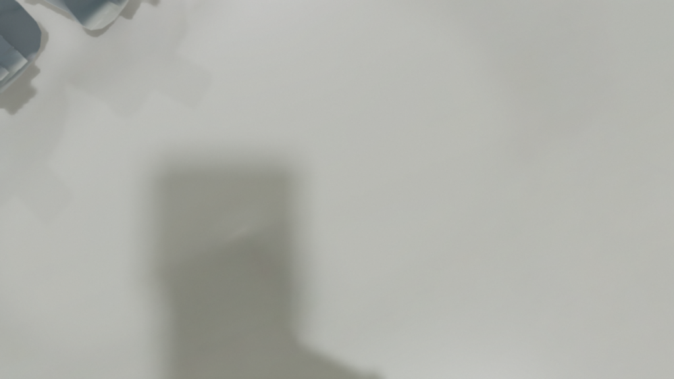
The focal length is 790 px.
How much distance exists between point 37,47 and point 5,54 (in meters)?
0.017

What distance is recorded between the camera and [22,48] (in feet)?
0.577

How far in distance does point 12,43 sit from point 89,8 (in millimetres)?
18

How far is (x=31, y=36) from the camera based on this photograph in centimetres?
17.5

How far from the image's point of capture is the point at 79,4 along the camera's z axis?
167mm

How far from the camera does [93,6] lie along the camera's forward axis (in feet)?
0.567

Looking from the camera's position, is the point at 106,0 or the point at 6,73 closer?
the point at 6,73

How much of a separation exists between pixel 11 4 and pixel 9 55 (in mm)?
10

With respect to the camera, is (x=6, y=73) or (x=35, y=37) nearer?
(x=6, y=73)

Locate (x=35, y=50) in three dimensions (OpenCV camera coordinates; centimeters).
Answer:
(-6.9, -3.2, 18.0)

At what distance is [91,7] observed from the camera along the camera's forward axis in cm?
17.2

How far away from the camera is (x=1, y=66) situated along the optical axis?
6.04 inches

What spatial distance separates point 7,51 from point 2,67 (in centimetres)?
1.1

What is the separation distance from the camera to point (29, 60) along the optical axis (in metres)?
0.181

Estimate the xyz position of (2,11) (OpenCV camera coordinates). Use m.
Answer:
(-0.069, -0.037, 0.163)

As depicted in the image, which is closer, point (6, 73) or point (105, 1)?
point (6, 73)

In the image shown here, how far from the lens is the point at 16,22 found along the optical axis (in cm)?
16.8

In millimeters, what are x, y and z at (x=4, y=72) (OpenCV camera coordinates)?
(-65, -23, 155)

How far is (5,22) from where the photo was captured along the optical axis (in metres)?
0.166
